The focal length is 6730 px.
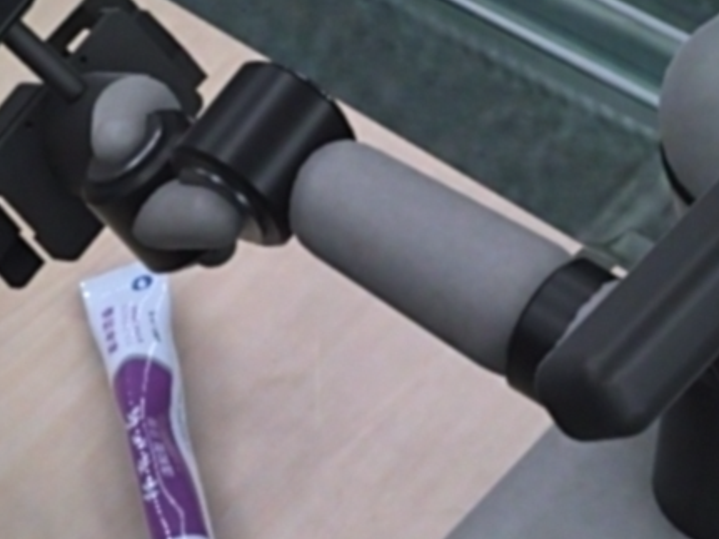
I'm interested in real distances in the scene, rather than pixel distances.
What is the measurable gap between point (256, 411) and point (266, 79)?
14.64 inches

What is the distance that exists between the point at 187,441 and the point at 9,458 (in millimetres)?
85

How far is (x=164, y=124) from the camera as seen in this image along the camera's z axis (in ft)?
9.562

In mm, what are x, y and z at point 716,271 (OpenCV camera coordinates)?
(118, 1, 2231)

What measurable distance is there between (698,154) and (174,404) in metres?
0.730

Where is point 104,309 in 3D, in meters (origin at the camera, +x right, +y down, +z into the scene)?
(-0.122, 0.019, 3.227)

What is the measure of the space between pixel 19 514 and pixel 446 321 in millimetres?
405

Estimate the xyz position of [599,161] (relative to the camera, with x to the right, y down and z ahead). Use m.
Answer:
(0.146, -0.066, 4.084)

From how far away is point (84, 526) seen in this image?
10.399 ft

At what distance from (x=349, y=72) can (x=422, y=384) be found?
0.904 metres

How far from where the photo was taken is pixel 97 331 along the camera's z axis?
322.2 cm

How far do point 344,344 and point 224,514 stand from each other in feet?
0.387

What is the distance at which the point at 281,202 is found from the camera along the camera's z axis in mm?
2863

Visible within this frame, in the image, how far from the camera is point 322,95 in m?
2.874

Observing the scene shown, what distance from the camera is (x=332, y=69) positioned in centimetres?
411.8

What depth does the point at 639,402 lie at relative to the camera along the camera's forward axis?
2.207 metres

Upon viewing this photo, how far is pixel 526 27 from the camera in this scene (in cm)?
412.1

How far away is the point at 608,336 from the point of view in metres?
2.213
